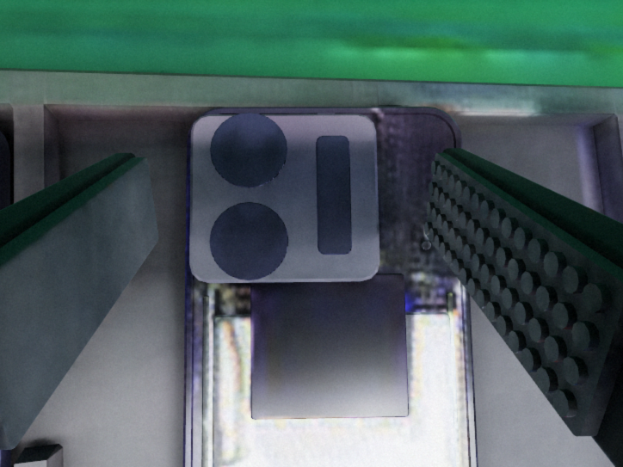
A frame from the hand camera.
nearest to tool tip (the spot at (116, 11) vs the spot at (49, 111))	The spot at (49, 111)
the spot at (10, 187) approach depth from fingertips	1.1 cm
